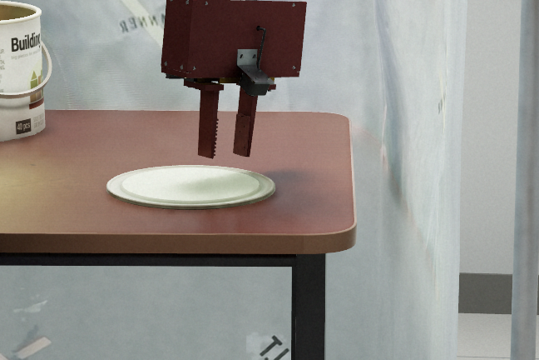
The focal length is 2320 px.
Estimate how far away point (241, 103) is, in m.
2.513
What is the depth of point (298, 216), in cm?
237.1
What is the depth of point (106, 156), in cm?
262.8
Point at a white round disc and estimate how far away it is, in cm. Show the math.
Pixel: (238, 182)
Edges: (106, 187), (275, 187)
Apparent size = 275 - 106 = 169 px
Physical size ≈ 18.0 cm
Depth = focal length × physical size / apparent size = 2320 × 18.0 / 169 = 247.1 cm
